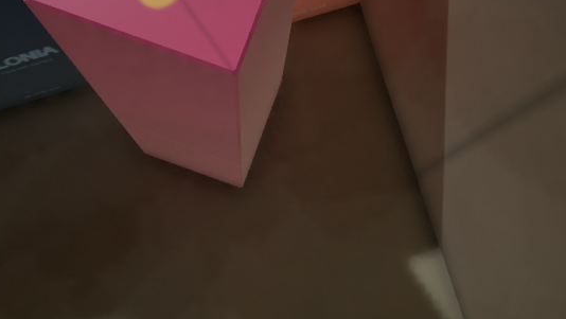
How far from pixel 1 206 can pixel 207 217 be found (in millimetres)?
97

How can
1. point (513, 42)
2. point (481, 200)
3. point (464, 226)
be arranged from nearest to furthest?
point (513, 42), point (481, 200), point (464, 226)

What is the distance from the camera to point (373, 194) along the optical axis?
36.6cm

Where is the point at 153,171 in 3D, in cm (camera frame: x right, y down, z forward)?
(-6.2, 0.6, 36.2)

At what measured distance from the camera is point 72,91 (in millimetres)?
367

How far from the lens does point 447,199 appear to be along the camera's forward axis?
32.8 cm

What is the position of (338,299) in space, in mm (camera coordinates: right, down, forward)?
(26, 65, 357)

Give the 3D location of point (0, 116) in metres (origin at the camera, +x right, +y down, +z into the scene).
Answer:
(-0.136, -0.021, 0.363)

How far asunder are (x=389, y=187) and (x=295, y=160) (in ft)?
0.15

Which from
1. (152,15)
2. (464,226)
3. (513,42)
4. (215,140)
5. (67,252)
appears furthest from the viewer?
(67,252)

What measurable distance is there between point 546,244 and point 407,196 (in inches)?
5.12

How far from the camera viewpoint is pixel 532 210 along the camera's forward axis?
24.1cm

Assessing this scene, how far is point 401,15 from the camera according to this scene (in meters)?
0.32

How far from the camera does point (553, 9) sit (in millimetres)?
192

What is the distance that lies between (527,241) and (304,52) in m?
0.16

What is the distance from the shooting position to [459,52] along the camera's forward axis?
26.4cm

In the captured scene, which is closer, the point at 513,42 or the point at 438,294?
the point at 513,42

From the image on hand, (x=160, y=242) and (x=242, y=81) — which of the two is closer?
(x=242, y=81)

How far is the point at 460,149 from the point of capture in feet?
0.96

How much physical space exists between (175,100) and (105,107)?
16.4 centimetres

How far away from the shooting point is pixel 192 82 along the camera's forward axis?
0.18m

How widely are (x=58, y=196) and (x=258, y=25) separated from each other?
0.22 meters

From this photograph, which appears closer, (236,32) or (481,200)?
(236,32)
